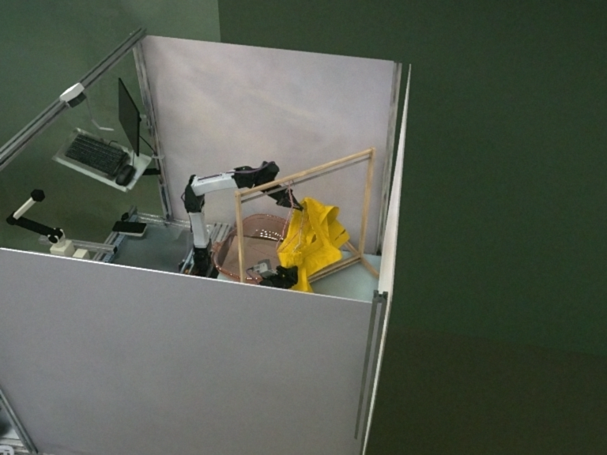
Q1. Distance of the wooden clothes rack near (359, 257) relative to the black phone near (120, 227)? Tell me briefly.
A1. Just about 3.7 feet.

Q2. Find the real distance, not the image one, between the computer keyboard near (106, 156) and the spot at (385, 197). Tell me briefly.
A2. Best guess: 4.1 feet.

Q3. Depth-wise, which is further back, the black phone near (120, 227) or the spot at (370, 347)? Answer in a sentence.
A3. It's the black phone near (120, 227).

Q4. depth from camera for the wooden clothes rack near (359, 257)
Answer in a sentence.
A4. It's about 8.4 feet away.

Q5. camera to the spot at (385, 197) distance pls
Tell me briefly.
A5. 8.0 feet or so.

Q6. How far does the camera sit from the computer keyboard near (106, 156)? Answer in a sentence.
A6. I'd estimate 8.3 feet.

